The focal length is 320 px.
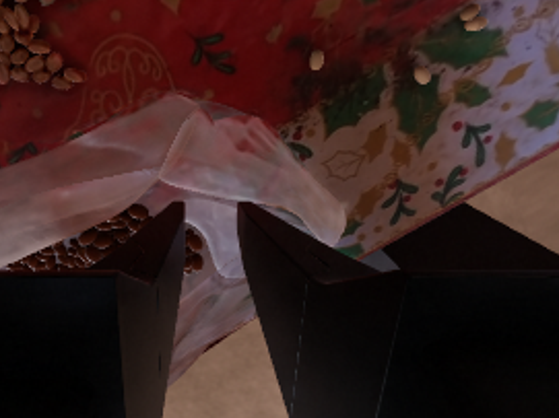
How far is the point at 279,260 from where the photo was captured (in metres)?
0.077

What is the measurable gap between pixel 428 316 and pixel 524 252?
0.492 meters

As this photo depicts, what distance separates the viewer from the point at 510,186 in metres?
1.305

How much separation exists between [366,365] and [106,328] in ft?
0.116

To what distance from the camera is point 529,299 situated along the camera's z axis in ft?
0.163

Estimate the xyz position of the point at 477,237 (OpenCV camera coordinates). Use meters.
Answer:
(0.218, 0.018, 0.511)

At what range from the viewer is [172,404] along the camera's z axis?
1404 mm

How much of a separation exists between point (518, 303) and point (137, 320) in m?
0.047

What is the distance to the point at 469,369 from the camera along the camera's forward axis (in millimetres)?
47

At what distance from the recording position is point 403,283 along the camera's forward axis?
0.147ft

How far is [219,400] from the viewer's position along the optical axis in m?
1.458

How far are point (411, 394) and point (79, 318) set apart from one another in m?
0.042

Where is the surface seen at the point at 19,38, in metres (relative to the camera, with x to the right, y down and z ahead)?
(-0.114, -0.074, 0.098)

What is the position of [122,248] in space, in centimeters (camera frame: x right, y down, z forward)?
(-3.6, 0.8, 6.5)

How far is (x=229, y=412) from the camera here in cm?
150.8

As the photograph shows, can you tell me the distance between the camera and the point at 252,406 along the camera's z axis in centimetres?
152.2
